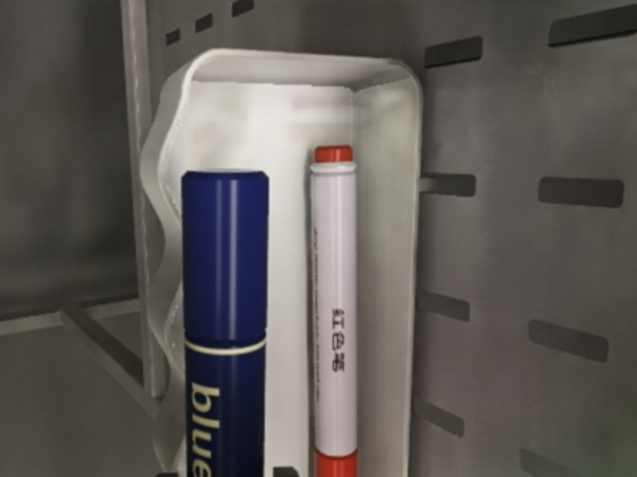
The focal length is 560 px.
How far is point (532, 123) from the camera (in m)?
0.150
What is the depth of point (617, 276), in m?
0.136
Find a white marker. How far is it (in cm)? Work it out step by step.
Position in the image: (341, 405)
Edge pixels: (333, 146), (333, 455)
Span in the image = 455 − 146 = 309 px
Actual span ≈ 11.0 cm
Depth = focal length × actual span ÷ span in the image = 560 × 11.0 ÷ 309 = 19.9 cm
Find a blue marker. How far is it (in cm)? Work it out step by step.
Position in the image: (210, 447)
Edge pixels: (185, 418), (264, 418)
Span in the image = 264 − 185 = 79 px
Actual span ≈ 1.5 cm
Depth = focal length × actual span ÷ span in the image = 560 × 1.5 ÷ 79 = 10.6 cm
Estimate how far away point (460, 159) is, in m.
0.171
